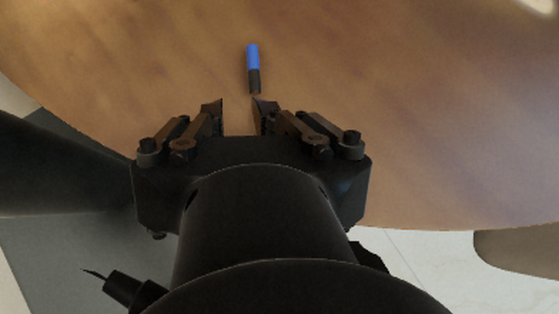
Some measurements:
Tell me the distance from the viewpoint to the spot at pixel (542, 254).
58.3 centimeters
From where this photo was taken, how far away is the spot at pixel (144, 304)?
7.5 centimeters
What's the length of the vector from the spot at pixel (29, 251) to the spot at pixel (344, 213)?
85.4 centimeters
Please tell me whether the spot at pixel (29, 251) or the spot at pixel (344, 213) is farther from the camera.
The spot at pixel (29, 251)
